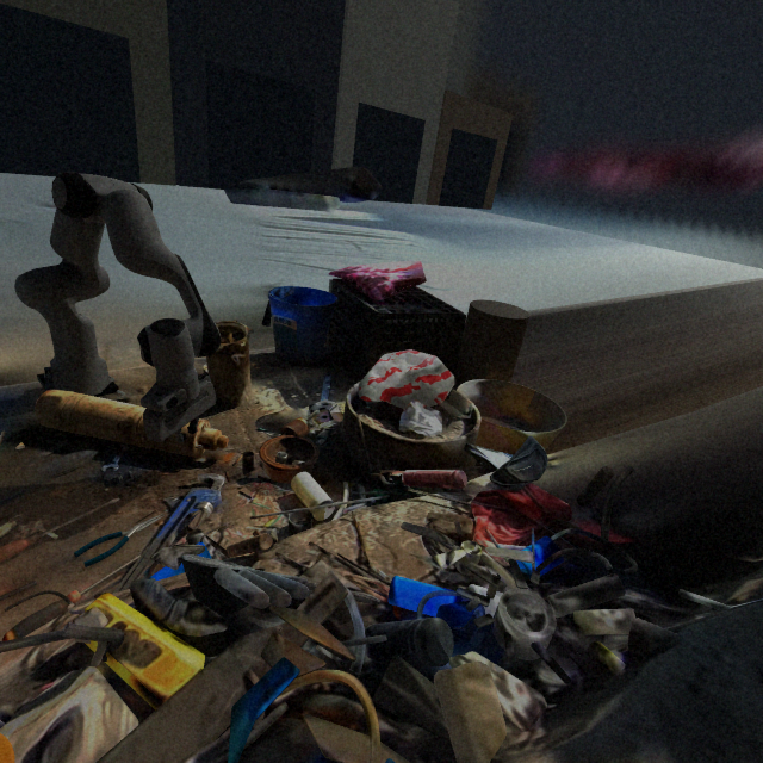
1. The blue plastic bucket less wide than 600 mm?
yes
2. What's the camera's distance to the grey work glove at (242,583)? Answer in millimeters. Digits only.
585
